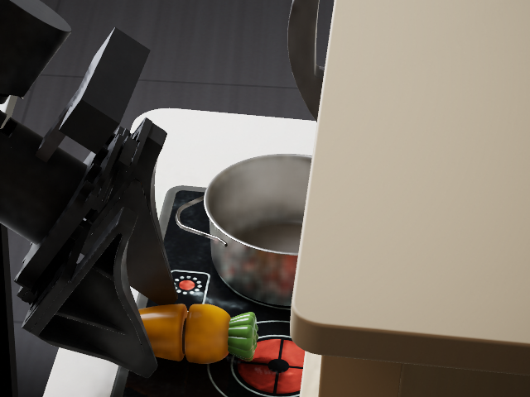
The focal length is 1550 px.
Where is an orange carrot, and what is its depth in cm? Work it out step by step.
Position in the image: (204, 335)
Opposite edges: (197, 363), (198, 304)
Size in the image = sqrt((198 - 197)^2 + (363 - 304)^2) = 59 px
Actual size: about 3.7 cm
Distance = focal length * actual size / size in the image = 1550 * 3.7 / 59 = 97.2 cm
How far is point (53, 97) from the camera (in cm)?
234.8
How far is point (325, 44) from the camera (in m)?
2.520
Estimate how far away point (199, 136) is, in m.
1.229
